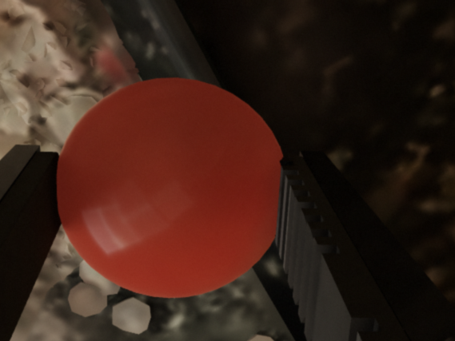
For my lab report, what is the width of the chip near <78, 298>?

1.2 cm

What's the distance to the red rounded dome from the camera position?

8.5 cm

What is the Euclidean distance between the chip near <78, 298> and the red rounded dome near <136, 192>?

12.4 cm

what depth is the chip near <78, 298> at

20.0 cm

